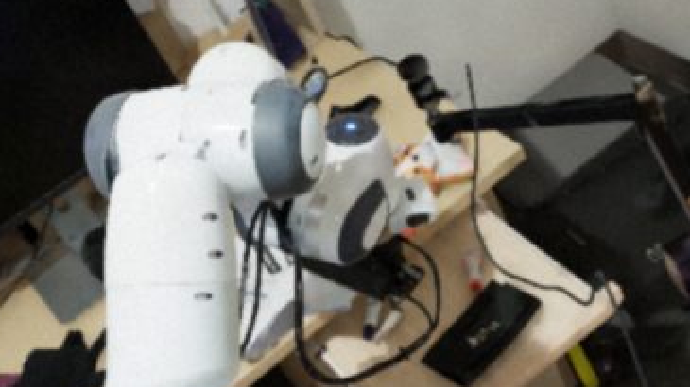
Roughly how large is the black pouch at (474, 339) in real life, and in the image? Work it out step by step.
Physical size: about 16.6 cm
Edges: (443, 375), (521, 289)
Apparent size = sqrt((521 - 443)^2 + (375 - 289)^2) = 116 px
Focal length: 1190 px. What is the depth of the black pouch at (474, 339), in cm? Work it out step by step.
Distance = focal length * physical size / apparent size = 1190 * 16.6 / 116 = 170.3 cm
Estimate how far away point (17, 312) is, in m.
2.01
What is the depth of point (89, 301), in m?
1.94
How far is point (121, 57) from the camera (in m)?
1.82
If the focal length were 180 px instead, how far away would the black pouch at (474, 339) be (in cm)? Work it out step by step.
Distance = focal length * physical size / apparent size = 180 * 16.6 / 116 = 25.8 cm
